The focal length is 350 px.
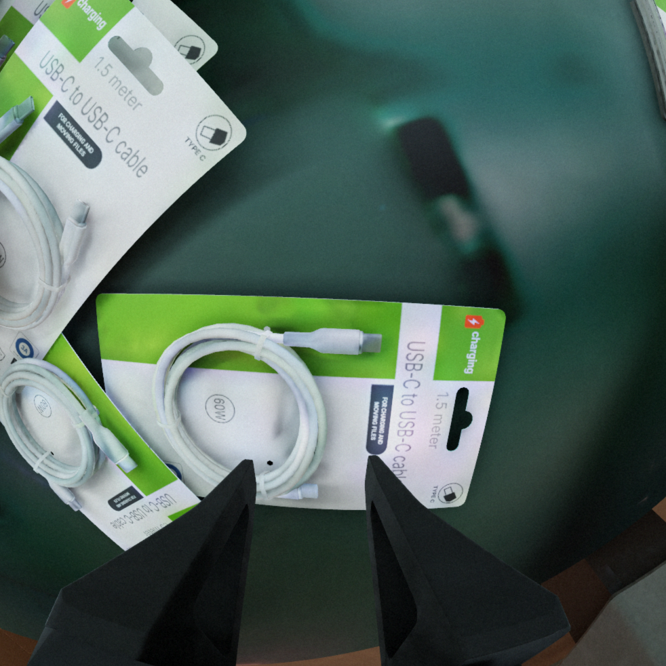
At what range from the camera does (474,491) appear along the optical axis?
0.174 m

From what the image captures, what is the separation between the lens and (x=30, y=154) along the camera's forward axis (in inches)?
3.50

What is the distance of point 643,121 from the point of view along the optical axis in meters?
0.126

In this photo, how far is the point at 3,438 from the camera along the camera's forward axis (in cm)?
15.7

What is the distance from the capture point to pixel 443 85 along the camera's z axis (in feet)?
0.408

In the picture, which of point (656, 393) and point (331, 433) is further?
point (656, 393)

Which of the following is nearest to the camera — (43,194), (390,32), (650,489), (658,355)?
(43,194)

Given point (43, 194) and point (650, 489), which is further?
point (650, 489)

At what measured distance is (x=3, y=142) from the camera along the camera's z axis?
8.2cm

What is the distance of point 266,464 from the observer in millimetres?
151

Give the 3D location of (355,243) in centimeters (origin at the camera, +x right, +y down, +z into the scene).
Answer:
(0.9, -3.6, 14.0)

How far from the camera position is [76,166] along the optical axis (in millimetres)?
97

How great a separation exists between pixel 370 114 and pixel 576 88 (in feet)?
0.392

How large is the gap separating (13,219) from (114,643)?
0.156m

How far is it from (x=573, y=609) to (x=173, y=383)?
43.6 centimetres

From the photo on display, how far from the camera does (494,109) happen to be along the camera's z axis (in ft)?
0.418

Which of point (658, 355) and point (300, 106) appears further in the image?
point (658, 355)

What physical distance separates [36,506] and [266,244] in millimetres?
252

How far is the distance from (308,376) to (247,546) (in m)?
0.062

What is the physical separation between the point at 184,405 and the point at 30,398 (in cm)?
9.9

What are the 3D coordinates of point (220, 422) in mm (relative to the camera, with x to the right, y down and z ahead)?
(-50, 39, 147)

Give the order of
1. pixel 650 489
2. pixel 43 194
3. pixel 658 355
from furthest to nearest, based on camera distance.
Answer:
pixel 650 489, pixel 658 355, pixel 43 194

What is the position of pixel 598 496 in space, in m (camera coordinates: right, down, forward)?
(0.193, 0.118, 0.186)
